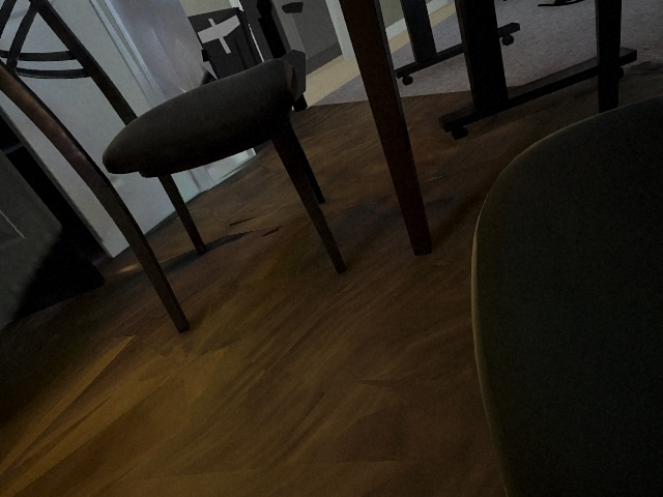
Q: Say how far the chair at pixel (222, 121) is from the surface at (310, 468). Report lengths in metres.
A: Roughly 0.652m.
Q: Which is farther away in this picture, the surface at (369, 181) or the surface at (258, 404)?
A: My answer is the surface at (369, 181).
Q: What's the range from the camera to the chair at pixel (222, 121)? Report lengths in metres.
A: 0.881m.
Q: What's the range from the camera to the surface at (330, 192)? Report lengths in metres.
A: Its depth is about 1.488m.
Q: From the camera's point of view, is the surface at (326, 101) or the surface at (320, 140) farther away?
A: the surface at (326, 101)
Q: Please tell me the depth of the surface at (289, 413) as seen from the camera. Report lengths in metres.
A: About 0.788m from the camera.
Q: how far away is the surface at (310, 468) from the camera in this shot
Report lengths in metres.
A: Around 0.687m.
